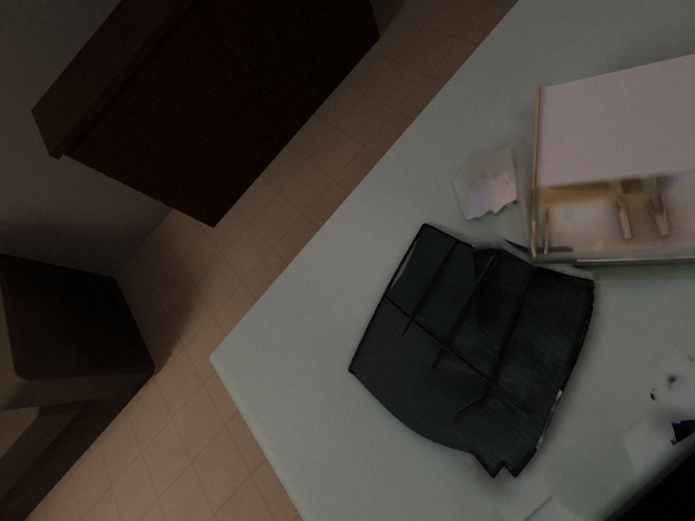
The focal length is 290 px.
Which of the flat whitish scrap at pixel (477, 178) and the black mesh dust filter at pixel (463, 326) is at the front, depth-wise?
The black mesh dust filter.
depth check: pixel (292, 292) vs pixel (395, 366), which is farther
Pixel (292, 292).
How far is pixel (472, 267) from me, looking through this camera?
Around 47.5 centimeters.
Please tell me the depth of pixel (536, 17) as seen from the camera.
Around 57.6 centimeters.
